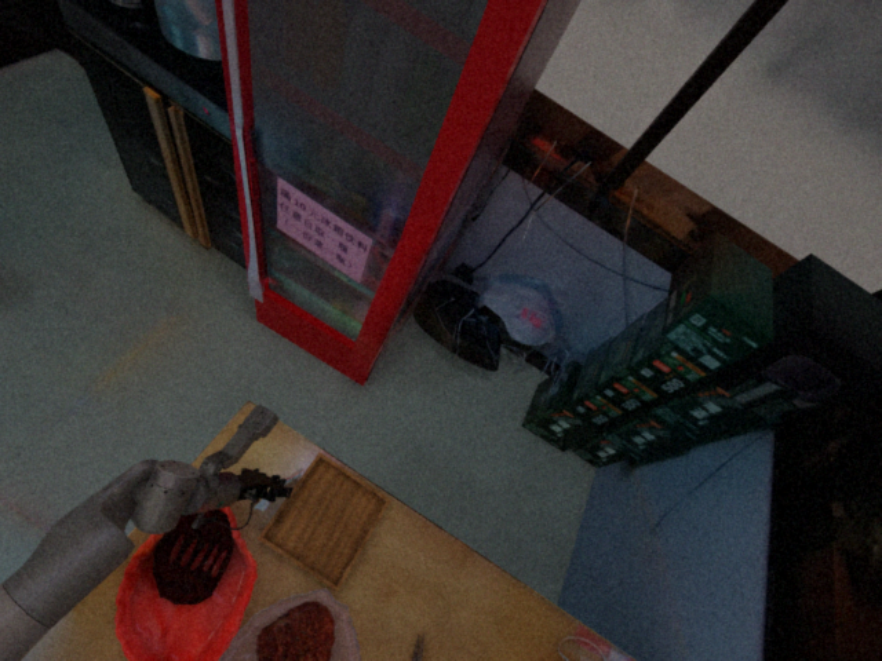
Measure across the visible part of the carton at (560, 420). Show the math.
True size ~ 33.7 cm
Opposite edges: (546, 378), (570, 448)
Size in the image = sqrt((570 - 546)**2 + (448 - 378)**2) = 74 px
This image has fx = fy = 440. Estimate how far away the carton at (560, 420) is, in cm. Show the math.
Distance = focal length * true size / size in the image = 440 * 33.7 / 74 = 200.4 cm
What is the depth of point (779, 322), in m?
1.21
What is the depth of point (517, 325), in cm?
183.1
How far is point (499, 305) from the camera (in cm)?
183.5
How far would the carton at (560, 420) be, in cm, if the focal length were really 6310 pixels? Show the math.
Distance = focal length * true size / size in the image = 6310 * 33.7 / 74 = 2873.6 cm
